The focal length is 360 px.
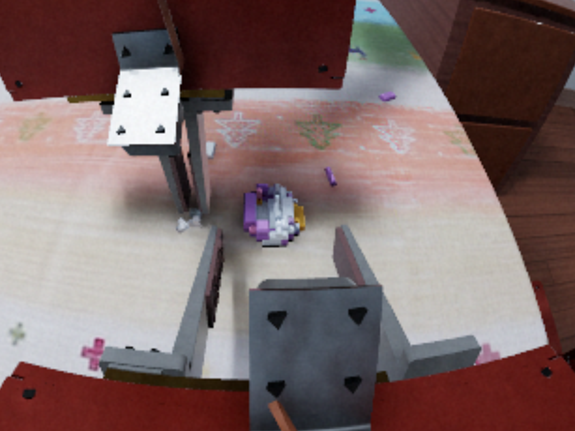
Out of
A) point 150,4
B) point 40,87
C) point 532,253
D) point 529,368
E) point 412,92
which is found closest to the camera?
point 529,368

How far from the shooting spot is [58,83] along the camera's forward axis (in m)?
0.133

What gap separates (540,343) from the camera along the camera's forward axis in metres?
0.200

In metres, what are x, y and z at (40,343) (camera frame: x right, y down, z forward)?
(-0.149, 0.086, 0.180)

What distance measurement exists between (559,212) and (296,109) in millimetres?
1456

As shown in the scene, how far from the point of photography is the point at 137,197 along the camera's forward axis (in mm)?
250

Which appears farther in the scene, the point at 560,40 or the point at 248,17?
the point at 560,40

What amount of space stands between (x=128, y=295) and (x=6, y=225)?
0.412 feet

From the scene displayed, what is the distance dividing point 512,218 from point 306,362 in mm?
1417

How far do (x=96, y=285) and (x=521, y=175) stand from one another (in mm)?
1611

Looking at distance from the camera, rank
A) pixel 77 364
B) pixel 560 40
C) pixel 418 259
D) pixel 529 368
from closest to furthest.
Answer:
pixel 529 368 < pixel 77 364 < pixel 418 259 < pixel 560 40

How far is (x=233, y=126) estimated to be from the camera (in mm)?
300

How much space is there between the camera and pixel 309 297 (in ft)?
0.233

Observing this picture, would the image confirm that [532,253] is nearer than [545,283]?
No

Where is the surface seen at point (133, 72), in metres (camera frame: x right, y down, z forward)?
(-0.063, -0.058, 0.130)

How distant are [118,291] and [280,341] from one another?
173mm

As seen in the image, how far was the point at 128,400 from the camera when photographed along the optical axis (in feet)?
0.253

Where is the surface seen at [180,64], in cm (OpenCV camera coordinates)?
(-4.1, -5.8, 12.7)

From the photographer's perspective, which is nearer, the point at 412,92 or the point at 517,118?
the point at 412,92

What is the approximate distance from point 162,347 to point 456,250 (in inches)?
7.99

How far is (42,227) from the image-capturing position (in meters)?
0.227

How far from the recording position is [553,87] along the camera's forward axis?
801 mm

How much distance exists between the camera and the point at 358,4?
47.8 centimetres
